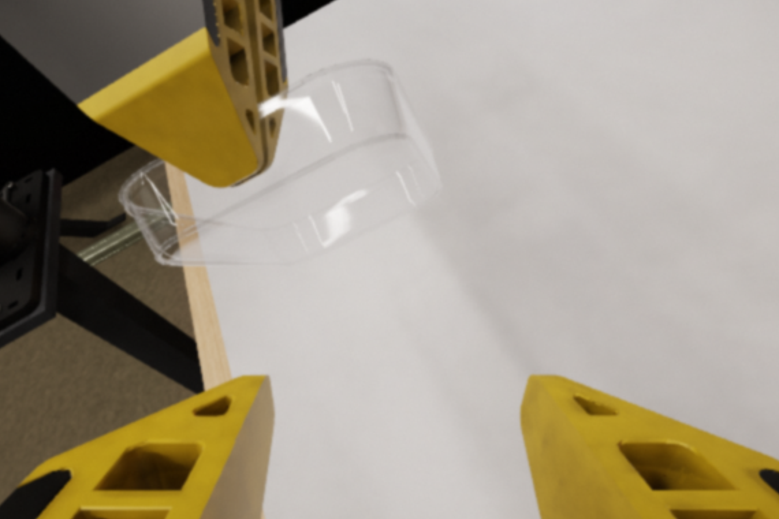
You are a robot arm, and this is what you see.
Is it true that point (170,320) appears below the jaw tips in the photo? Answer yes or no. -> no
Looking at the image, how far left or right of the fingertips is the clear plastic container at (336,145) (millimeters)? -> left: 14
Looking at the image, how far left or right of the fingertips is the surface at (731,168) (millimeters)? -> right: 225
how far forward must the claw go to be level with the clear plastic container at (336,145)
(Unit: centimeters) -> 5.8
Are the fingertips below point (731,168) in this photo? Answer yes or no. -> yes
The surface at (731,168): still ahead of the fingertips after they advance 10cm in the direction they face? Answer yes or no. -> yes
